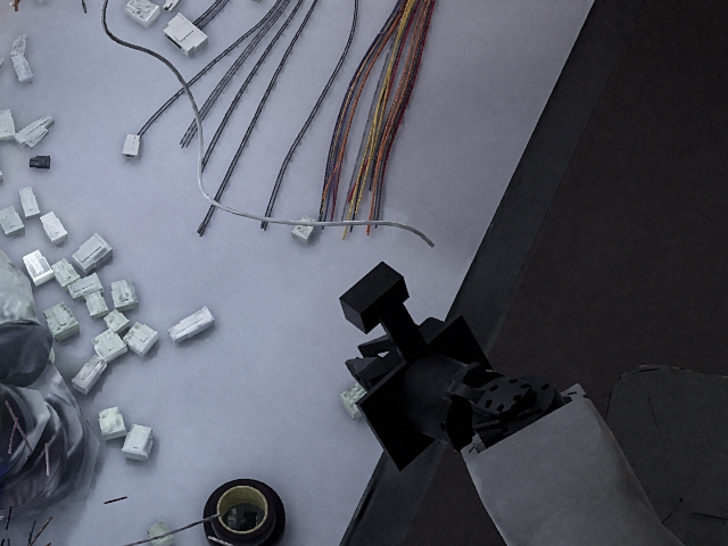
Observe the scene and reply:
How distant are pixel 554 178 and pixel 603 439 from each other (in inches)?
19.08

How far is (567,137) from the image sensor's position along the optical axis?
1.890 m

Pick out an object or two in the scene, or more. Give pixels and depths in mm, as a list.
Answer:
- black tape roll (251,486): 1706 mm

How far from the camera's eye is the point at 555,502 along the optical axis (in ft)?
4.582

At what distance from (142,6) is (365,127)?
0.217 meters

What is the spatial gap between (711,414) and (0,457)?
91.3cm

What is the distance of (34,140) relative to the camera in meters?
1.873

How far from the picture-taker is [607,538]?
1.334 m

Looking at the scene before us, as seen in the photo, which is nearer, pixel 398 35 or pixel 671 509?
pixel 398 35

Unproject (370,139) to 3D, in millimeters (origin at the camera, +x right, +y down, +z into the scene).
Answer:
(5, -109, 1881)

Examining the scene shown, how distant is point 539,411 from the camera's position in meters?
1.518

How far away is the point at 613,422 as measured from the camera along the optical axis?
2352 mm

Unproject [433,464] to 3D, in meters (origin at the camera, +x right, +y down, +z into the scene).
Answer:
(0.054, 0.147, 1.774)

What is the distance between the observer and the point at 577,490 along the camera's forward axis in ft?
4.580

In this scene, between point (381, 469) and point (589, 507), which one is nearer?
point (589, 507)

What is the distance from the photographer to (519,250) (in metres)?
1.843

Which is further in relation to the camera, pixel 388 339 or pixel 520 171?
pixel 520 171

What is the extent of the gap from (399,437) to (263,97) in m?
0.383
